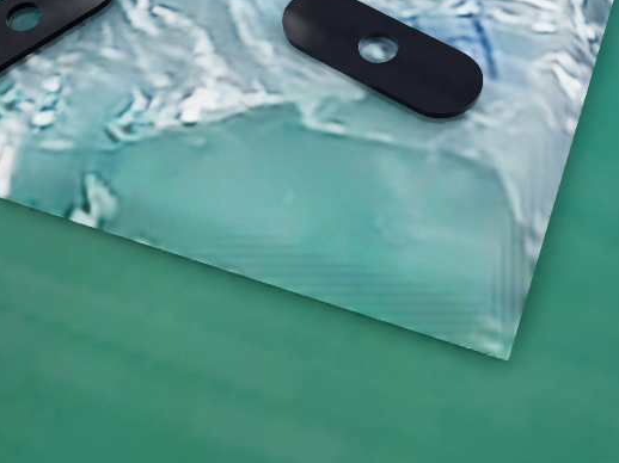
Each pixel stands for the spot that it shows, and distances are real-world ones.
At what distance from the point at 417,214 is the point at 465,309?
0.062ft

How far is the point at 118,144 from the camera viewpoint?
0.604ft

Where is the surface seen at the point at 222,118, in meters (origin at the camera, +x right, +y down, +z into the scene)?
(-0.016, -0.021, 0.185)

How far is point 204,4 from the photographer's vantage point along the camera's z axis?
19.9 cm

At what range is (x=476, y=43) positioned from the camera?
190mm

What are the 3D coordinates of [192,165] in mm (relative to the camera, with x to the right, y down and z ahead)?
(-21, -12, 181)

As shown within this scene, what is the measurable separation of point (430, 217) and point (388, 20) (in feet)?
0.140

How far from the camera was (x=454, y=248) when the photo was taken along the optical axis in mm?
170

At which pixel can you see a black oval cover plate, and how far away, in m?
[326, 17], 0.192 m

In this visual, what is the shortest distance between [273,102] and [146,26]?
0.033 m

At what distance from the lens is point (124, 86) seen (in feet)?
0.625

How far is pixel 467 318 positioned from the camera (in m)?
0.167

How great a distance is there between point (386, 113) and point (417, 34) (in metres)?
0.018

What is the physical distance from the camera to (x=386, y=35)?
7.46 inches

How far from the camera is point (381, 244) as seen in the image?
171 mm
